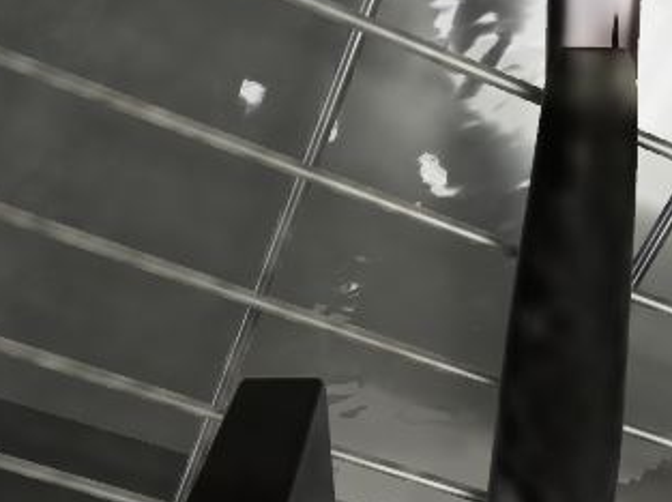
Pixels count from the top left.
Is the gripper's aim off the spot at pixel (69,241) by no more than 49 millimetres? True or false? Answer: false
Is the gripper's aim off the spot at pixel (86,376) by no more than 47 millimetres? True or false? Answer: false
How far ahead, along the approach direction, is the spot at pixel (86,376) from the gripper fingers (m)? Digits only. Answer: 0.07
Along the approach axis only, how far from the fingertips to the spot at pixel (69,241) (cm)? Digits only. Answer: 7
